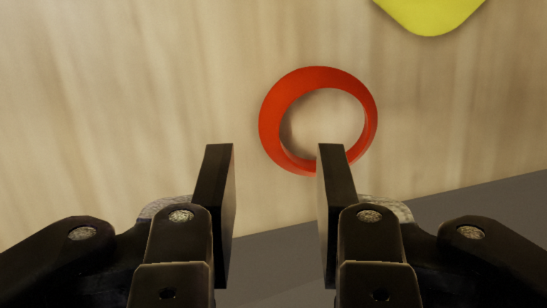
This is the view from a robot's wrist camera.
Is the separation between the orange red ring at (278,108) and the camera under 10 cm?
no
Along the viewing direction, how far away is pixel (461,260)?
10.1 cm
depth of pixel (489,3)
17.8 cm
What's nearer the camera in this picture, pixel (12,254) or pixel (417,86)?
pixel (12,254)
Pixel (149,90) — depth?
19.2 cm
